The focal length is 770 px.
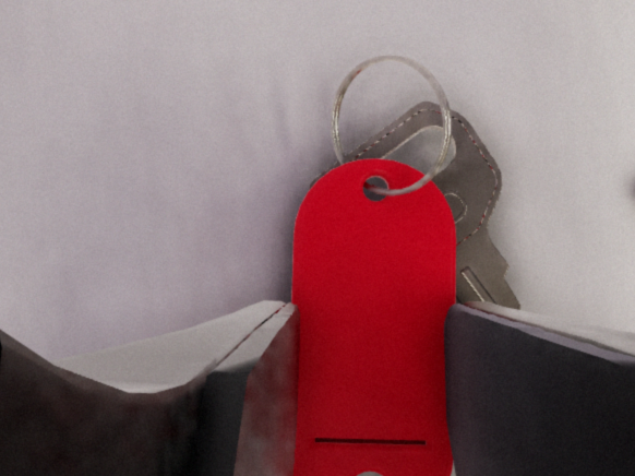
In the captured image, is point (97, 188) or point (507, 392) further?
point (97, 188)

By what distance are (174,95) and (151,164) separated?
0.01 m

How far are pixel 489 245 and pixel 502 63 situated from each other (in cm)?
3.4

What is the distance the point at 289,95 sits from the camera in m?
0.12

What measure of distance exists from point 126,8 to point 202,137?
25 millimetres

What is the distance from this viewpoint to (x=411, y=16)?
0.407 feet

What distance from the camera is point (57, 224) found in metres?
0.12

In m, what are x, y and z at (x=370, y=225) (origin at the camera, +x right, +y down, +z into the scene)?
(0.007, -0.002, 0.103)

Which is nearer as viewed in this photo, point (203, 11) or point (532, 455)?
point (532, 455)

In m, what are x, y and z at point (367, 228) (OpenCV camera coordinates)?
(0.007, -0.001, 0.103)

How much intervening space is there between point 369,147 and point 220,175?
0.088 feet

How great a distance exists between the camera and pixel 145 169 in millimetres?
121

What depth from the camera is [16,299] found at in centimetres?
11.9

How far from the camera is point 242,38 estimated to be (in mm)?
124

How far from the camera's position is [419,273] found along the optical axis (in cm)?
10.2

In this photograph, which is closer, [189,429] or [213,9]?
[189,429]

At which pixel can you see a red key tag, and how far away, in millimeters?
(375,254), 102 millimeters

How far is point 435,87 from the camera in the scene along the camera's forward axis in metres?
0.10
